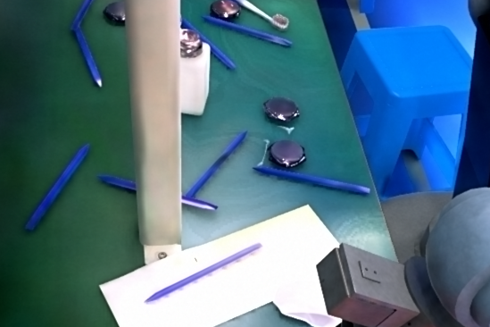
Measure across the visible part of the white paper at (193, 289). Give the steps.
True size ≈ 26.6 cm
Opposite edges: (117, 322), (328, 231)
Size in the image = √((328 - 117)² + (322 - 231)²) = 230 px
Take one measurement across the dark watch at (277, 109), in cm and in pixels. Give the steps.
True size ≈ 4.7 cm
Opposite edges: (264, 109), (298, 109)
Size in the image = 298 - 264 = 34 px
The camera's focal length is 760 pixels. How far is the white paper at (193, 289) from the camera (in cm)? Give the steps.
Distance from the camera = focal length × true size / size in the image = 760 × 26.6 / 230 = 87.9 cm
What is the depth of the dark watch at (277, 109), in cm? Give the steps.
Distance from the camera = focal length × true size / size in the image = 760 × 4.7 / 34 = 105.1 cm
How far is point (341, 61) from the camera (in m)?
2.47
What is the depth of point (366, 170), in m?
1.01
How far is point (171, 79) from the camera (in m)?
0.70
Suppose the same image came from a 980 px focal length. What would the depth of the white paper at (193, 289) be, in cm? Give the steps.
Distance from the camera = focal length × true size / size in the image = 980 × 26.6 / 230 = 113.3 cm
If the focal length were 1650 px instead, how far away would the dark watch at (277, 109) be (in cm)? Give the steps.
Distance from the camera = focal length × true size / size in the image = 1650 × 4.7 / 34 = 228.1 cm
